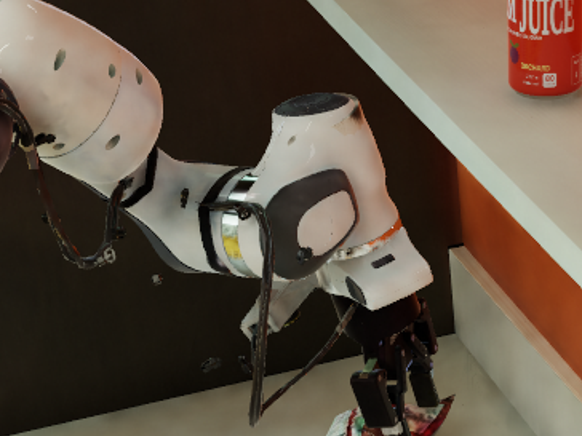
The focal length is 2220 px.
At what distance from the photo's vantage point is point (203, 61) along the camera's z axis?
2213 millimetres

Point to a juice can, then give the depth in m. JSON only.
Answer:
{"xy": [558, 63], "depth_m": 1.623}

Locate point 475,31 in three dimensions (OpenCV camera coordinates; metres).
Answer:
(0.149, -0.151, 1.792)

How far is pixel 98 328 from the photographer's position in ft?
7.521

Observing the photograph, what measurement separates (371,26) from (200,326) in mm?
598

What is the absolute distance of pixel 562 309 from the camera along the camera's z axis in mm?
2092

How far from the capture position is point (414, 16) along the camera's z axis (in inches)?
72.09

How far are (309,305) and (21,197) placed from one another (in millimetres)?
334

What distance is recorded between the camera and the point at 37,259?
224.6 cm

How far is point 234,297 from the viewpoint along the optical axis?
2.322 meters

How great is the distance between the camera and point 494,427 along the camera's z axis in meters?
2.218

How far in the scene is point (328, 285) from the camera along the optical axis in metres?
2.011

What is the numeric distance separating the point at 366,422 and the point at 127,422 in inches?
14.15

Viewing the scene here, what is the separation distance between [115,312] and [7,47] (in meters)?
0.657

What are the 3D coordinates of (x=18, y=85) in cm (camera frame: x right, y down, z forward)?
(-20.3, -9.9, 167.9)
